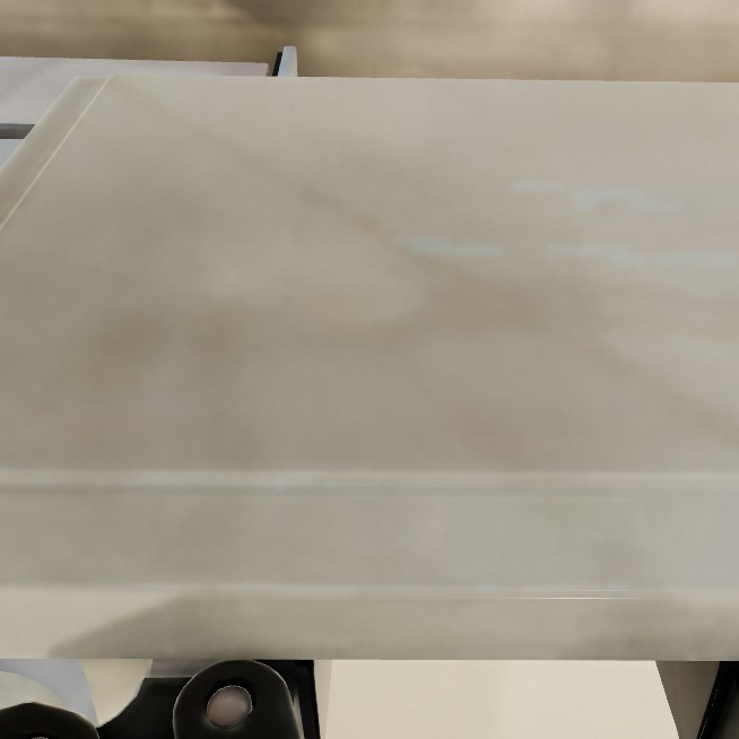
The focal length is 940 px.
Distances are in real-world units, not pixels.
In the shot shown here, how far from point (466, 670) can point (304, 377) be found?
7.85 inches

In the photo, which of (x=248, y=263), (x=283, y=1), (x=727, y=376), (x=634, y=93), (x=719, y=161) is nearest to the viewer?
(x=727, y=376)

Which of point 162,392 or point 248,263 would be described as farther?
point 248,263

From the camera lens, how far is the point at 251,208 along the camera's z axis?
15.4cm

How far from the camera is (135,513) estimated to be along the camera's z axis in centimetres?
10.0

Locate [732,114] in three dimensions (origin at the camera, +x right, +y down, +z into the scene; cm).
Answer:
(7.4, -5.2, 18.9)

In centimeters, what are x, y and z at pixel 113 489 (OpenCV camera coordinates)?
(-2.7, 1.3, 10.2)

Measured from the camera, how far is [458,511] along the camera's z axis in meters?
0.100

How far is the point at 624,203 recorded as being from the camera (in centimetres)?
15.6

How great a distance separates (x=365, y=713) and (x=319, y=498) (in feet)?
0.734

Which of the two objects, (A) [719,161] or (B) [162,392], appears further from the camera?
(A) [719,161]

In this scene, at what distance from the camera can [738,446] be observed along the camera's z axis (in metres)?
0.105

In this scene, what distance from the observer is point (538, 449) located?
10.5 cm

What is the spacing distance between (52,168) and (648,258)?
102 millimetres

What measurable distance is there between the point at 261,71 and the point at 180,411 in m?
0.738

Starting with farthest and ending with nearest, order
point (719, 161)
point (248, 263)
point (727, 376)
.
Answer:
point (719, 161)
point (248, 263)
point (727, 376)

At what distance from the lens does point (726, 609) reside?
95mm

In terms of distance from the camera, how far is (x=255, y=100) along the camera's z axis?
0.638 feet

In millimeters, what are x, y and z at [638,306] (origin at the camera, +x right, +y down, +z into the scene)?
(37, -9, 129)

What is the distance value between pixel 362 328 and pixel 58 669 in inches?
10.19

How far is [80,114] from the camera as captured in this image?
0.623 ft

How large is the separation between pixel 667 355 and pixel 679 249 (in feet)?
0.098

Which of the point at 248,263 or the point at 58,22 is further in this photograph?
the point at 58,22
